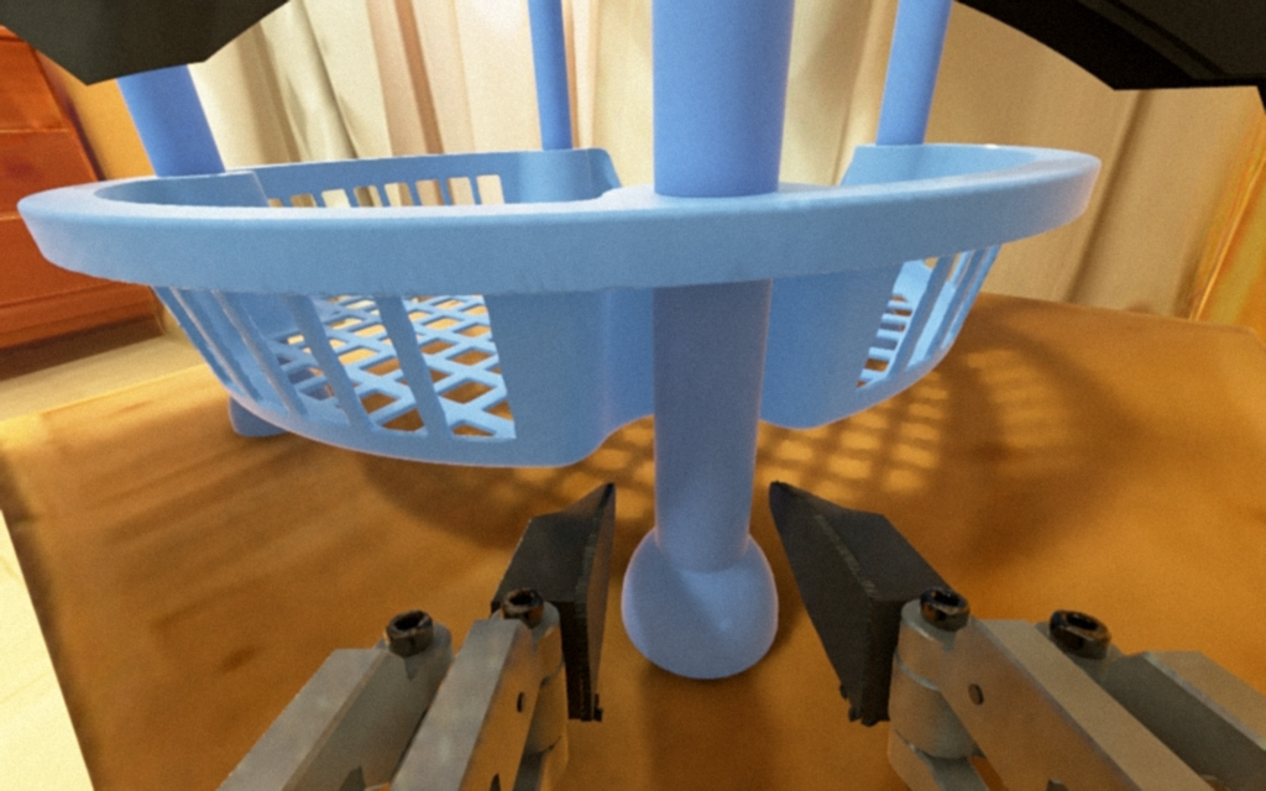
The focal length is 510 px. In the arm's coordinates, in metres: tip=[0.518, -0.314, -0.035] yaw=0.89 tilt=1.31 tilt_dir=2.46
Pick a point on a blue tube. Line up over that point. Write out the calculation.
Blue tube: at (550, 137)
Where the gripper would land: (688, 537)
Gap right in the picture ≈ -0.073 m
Gap up in the picture ≈ 0.270 m
Picture right, in the arm's axes = (cos(yaw), sin(yaw)) = (cos(0.89), sin(0.89)) = (0.629, 0.777)
Picture up, in the arm's axes = (-sin(yaw), cos(yaw)) = (-0.777, 0.629)
Move = gap right * picture right + gap up * picture up = -0.073 * (0.629, 0.777) + 0.270 * (-0.777, 0.629) = (-0.256, 0.113) m
Target = tip + move = (0.518, -0.314) + (-0.256, 0.113) = (0.262, -0.201) m
Distance to move = sqrt((-0.256)^2 + 0.113^2) = 0.280 m
Lined up already (within 0.02 m)? 0.280 >= 0.02, so no
